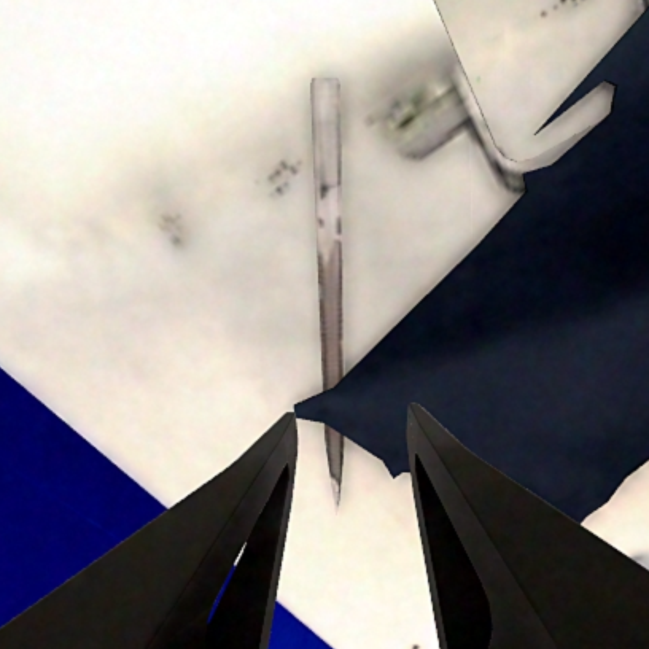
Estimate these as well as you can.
How far is the thin metal awl at pixel (326, 240) from me, looking through this camera? A rough figure will do.
6 inches.
Between the surface at (450, 97) and the surface at (563, 323), which is nearer the lens?
The surface at (450, 97).
Is the surface at (271, 213) in front of the surface at (403, 474), as seen from the camera? (yes/no)
Yes.
Relative to the surface at (606, 630), how far back does the surface at (617, 524) sit? A rough figure will do.
7 inches.
What's the distance to the surface at (511, 225) from the camera position? A rough figure will do.
5 inches.
How far is the surface at (271, 213) from the thin metal awl at pixel (326, 240)? A rough figure will do.
1 inch.
